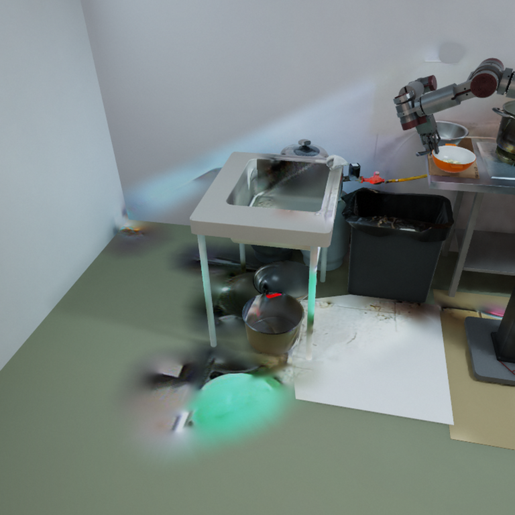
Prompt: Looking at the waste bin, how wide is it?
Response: 0.46 meters

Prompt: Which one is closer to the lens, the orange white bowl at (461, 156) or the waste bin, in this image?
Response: The orange white bowl

